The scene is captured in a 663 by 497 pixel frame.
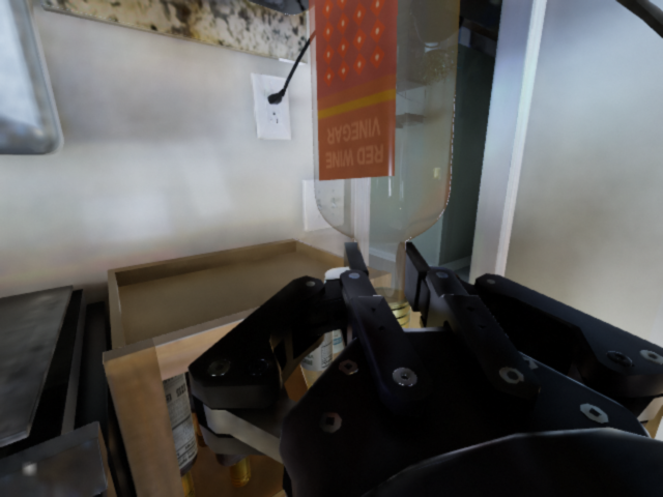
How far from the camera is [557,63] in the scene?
3.887ft

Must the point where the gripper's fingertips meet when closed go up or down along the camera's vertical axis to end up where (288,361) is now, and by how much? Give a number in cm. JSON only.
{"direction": "down", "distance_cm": 3.4}

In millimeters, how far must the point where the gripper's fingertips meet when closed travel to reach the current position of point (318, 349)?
327

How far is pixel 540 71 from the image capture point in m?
1.235

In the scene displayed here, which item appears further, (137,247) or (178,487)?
(137,247)

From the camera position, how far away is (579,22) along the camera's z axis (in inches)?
43.86

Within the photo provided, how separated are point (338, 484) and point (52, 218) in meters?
0.600

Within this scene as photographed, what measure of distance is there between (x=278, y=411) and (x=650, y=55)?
1561 millimetres

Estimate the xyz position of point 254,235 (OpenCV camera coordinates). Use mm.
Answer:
(-172, -29, 667)

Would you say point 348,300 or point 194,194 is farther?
point 194,194

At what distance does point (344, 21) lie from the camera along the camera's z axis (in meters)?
0.121

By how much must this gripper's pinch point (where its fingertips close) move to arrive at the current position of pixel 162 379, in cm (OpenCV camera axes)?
(-20.0, 12.9, 13.8)

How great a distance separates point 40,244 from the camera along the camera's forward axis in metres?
0.460

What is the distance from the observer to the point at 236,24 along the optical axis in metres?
0.535

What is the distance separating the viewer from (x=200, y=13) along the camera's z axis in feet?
1.638

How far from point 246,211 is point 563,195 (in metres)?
1.299

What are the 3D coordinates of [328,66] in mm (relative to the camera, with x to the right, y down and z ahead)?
(-1, -79, 130)

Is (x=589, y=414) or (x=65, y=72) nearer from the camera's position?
(x=589, y=414)

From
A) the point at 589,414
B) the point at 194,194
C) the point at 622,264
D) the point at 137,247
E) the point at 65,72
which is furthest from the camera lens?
the point at 622,264

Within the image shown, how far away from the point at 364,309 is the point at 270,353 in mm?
31

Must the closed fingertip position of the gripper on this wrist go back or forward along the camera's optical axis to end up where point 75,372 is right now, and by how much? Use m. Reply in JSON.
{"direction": "forward", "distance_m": 0.149}

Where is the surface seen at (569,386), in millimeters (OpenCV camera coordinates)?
(61, 35, 76)

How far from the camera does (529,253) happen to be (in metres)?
1.379

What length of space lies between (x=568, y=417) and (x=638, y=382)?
27 mm

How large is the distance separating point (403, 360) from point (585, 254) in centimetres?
152.5

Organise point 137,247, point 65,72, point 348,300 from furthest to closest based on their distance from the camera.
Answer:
point 137,247
point 65,72
point 348,300

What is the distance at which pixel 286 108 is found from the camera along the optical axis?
2.108 feet
